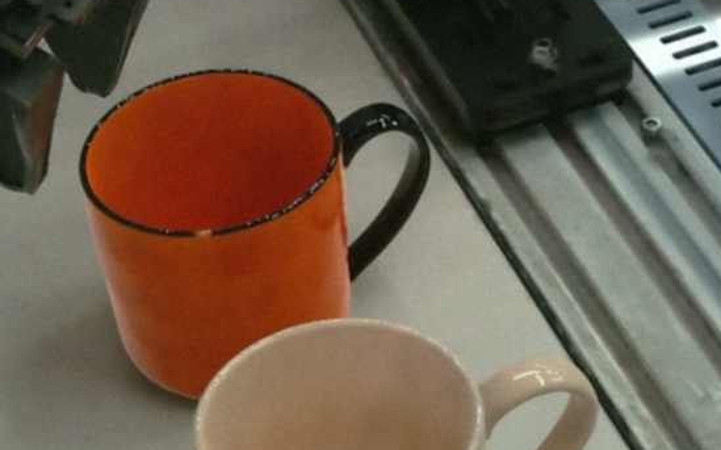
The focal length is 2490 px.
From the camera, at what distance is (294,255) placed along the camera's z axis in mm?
840

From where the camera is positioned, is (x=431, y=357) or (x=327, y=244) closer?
(x=431, y=357)

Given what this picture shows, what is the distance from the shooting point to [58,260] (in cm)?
94.8

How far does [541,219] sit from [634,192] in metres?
0.04

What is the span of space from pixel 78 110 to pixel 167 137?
5.00 inches

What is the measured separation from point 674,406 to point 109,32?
0.814ft

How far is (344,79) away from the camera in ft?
3.33

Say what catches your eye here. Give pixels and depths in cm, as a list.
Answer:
- pink cup (411, 428): 80.5 cm
- orange cup (202, 210): 92.2 cm

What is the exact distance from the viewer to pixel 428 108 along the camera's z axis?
994mm

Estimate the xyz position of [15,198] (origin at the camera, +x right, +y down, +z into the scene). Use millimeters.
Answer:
(-135, -10, 976)

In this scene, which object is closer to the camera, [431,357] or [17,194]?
[431,357]

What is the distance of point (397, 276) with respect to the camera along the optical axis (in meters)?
0.93

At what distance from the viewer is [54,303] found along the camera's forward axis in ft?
3.05

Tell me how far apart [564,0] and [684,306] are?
6.14 inches

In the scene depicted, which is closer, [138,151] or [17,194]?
[138,151]

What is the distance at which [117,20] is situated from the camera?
74.7cm

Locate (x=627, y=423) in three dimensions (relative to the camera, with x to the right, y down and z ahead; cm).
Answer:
(9.2, 6.8, 86.1)

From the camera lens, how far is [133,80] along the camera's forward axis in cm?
102.5
